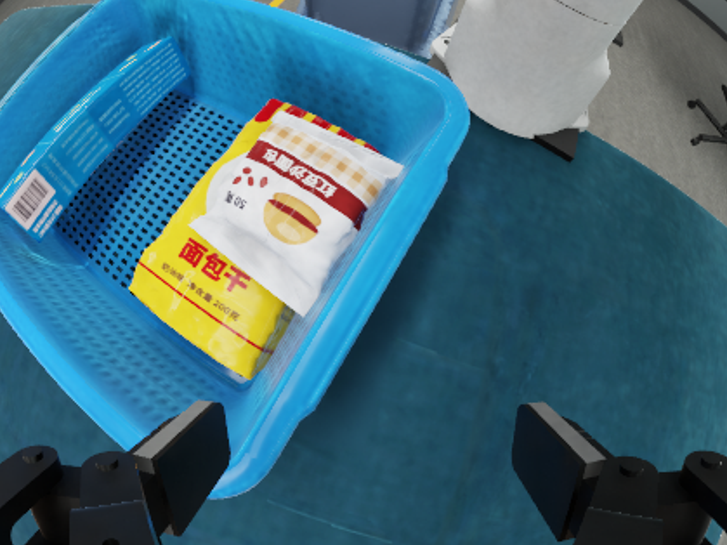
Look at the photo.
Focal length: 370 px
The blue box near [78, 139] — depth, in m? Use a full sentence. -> The camera's distance to the blue box near [78, 139] comes out to 0.209 m.
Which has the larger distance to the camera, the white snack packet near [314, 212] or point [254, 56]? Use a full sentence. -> Checking the white snack packet near [314, 212] against point [254, 56], the farther from the camera turns out to be point [254, 56].
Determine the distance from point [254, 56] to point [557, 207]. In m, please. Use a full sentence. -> Point [254, 56] and point [557, 207] sit about 0.287 m from each other.
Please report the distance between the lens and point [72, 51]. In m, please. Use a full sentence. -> From where the picture was taken, point [72, 51] is about 0.212 m away.
